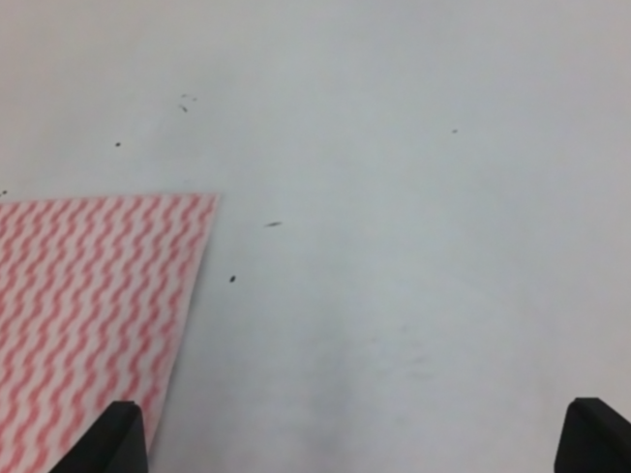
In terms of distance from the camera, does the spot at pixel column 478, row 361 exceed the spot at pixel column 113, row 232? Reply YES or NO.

NO

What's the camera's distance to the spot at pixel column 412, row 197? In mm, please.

approximately 389 millimetres

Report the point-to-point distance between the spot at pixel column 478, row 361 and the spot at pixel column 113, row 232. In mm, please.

approximately 274 millimetres

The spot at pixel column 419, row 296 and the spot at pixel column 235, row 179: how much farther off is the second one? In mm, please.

approximately 89 millimetres

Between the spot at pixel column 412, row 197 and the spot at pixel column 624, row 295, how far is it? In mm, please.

approximately 142 millimetres

